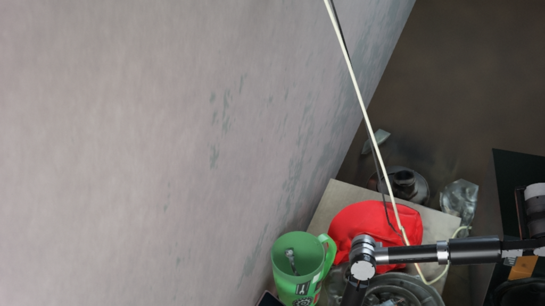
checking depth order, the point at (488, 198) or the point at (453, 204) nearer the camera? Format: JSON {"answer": "point at (488, 198)"}
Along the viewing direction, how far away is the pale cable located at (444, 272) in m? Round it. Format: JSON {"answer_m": 2.1}
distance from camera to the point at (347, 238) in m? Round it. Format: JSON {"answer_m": 2.1}
